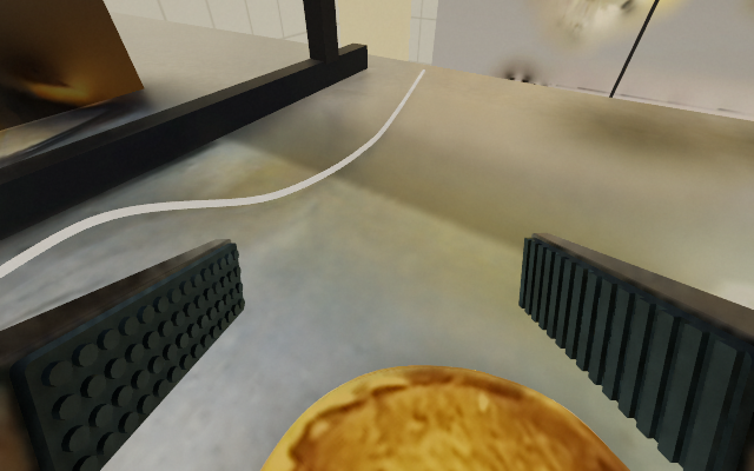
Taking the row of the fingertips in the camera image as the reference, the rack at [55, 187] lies above it.
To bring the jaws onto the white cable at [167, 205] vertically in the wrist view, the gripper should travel 1 cm up.
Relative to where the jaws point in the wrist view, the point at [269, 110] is 8 cm up.
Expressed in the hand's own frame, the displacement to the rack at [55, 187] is 21 cm to the left, 2 cm up and 10 cm forward.
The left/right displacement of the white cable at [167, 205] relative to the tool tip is 12 cm to the left.
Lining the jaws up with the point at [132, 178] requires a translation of 19 cm to the left and 2 cm up.
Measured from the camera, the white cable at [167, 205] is 18 cm away.
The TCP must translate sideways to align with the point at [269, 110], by 12 cm to the left.
